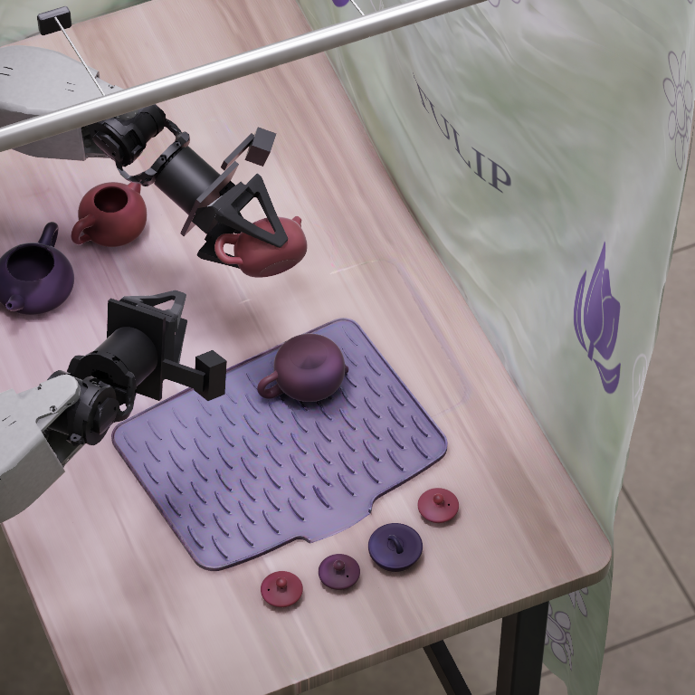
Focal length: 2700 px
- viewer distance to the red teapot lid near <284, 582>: 2.90 meters
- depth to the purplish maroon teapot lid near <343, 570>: 2.92 meters
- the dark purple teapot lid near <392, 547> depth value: 2.93 meters
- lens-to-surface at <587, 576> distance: 2.93 meters
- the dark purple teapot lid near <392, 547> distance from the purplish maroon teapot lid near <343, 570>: 0.06 meters
